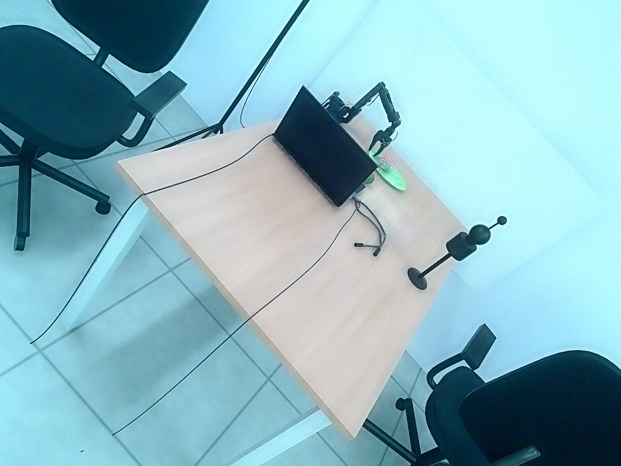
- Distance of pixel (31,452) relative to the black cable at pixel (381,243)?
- 1.20 metres
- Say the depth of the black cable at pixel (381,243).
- 1.64 metres
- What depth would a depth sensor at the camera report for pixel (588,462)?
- 1.38 metres
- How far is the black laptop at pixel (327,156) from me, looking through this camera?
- 1.55 metres
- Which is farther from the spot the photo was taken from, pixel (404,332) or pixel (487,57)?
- pixel (487,57)
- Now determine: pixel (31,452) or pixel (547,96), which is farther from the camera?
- pixel (547,96)
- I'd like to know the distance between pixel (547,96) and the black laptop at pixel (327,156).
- 1.03 metres
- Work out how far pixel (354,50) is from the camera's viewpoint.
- 2.24 metres
